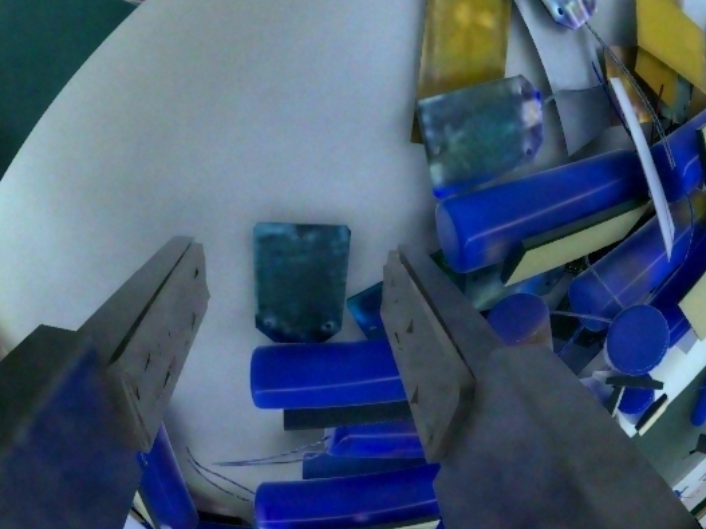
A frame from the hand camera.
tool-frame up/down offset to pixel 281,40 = up 49 millimeters
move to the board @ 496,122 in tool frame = right 49 millimeters, up 32 millimeters, forward 18 millimeters
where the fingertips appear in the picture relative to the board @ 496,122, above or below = below
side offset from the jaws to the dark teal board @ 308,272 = right 3 millimeters
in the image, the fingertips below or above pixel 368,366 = above
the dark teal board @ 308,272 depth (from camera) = 95 millimeters
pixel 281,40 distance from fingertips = 54 millimeters
